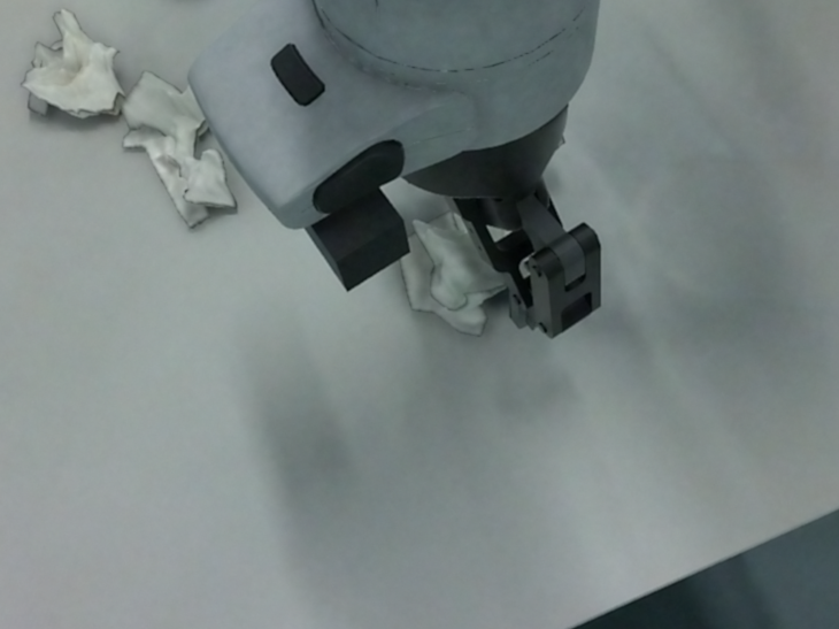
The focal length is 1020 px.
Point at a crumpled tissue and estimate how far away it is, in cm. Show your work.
Location: (202, 184)
Edge pixels: (138, 79), (204, 221)
Span in pixels = √((204 − 138)² + (221 − 79)²) = 157 px
Physical span ≈ 8.3 cm
Depth = focal length × physical span ÷ span in pixels = 1020 × 8.3 ÷ 157 = 53.9 cm
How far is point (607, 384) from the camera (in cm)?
47.3
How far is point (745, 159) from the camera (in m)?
0.515
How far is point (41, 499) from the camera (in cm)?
47.7
